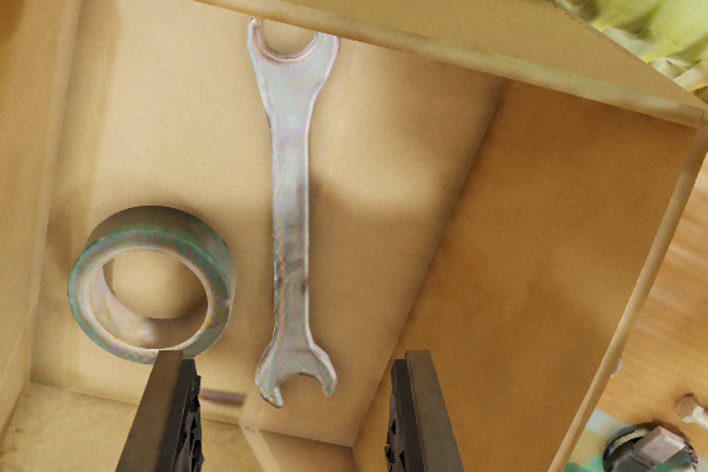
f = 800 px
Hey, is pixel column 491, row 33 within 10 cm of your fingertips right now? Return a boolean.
true
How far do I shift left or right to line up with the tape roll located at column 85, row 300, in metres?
0.068 m left
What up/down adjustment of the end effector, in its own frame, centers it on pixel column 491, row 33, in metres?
0.053 m up
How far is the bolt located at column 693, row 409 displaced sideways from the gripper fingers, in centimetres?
14.7 cm right
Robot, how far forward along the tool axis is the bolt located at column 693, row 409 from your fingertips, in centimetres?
13.1 cm
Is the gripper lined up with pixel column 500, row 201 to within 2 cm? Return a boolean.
false
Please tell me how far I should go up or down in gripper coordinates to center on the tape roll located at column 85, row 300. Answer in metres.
0.049 m down
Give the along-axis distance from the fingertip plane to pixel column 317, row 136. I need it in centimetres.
11.9 cm
